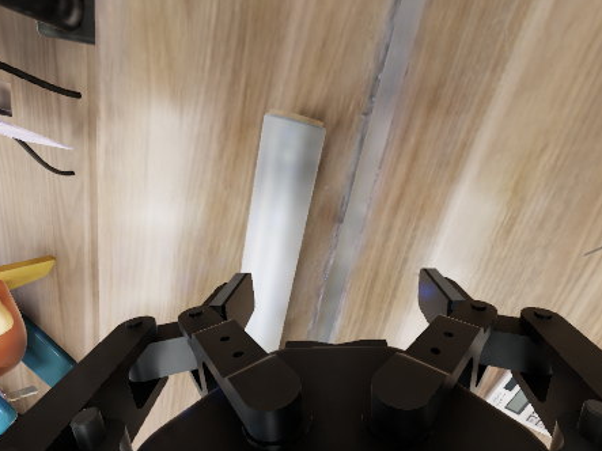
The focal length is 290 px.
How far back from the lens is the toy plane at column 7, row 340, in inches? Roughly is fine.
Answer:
The toy plane at column 7, row 340 has a depth from the camera of 16 in.
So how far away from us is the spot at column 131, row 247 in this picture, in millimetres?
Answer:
In this image, the depth of the spot at column 131, row 247 is roughly 330 mm.
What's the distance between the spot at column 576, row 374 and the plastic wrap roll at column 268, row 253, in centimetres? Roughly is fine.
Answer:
The distance of the spot at column 576, row 374 from the plastic wrap roll at column 268, row 253 is about 19 cm.
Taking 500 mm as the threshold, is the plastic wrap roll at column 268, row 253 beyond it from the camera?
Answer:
no
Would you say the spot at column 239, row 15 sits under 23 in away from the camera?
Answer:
yes
